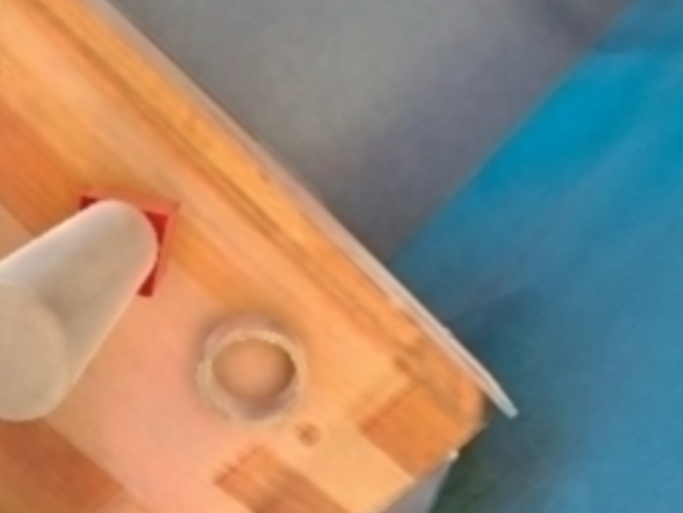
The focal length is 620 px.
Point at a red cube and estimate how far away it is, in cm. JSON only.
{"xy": [163, 222], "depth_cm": 19.2}
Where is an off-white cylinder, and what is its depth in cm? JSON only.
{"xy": [37, 326], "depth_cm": 10.4}
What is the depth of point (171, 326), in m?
0.231
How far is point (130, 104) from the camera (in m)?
0.217
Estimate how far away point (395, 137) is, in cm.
74.9
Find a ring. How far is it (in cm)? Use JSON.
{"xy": [215, 344], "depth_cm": 21.5}
